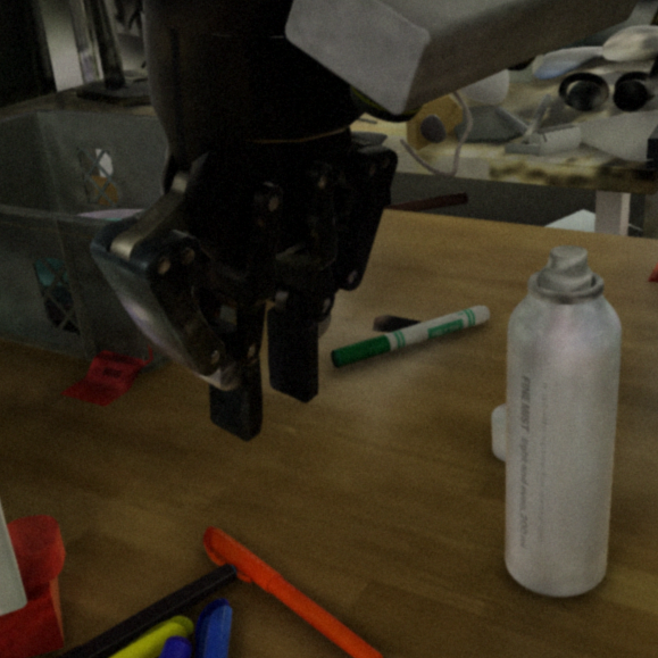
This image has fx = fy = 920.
* **point (2, 83)/the orange marker seen at (276, 588) closer to camera:** The orange marker seen at (276, 588).
* **the white spray can seen at (568, 493)/point (48, 359) closer to camera:** The white spray can seen at (568, 493).
* **the black marker seen at (224, 576)/point (303, 293) closer to camera:** Point (303, 293).
* **point (477, 565)/point (78, 223) closer to camera:** Point (477, 565).
* **distant one of point (105, 550), point (440, 299):** Point (440, 299).
* **Distance (the orange marker seen at (276, 588), point (105, 550)):** 11 centimeters.
* **the white spray can seen at (568, 493) / point (440, 299) distance:** 38 centimeters.
